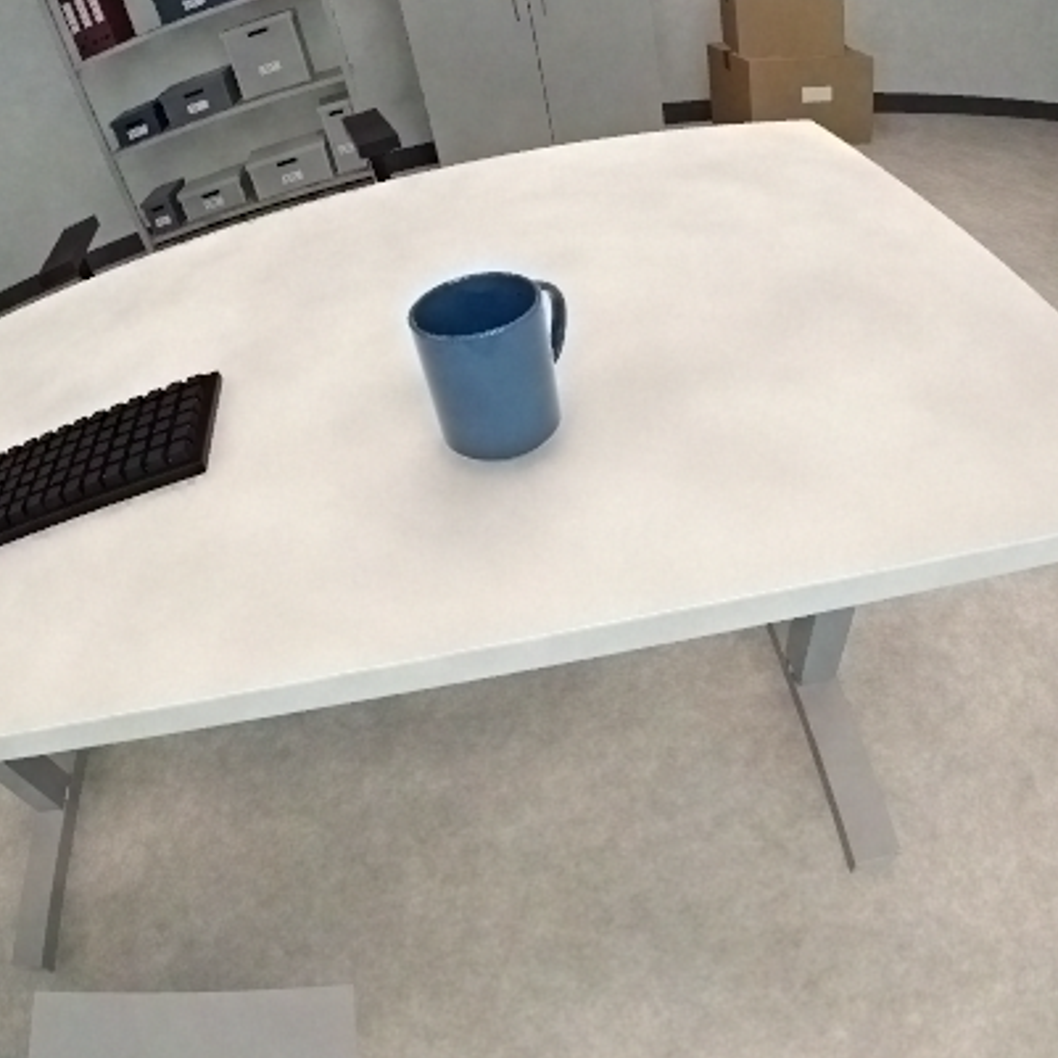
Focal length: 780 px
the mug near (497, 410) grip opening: 8 cm
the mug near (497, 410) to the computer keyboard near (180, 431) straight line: 26 cm
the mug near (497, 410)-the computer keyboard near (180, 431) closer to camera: The mug
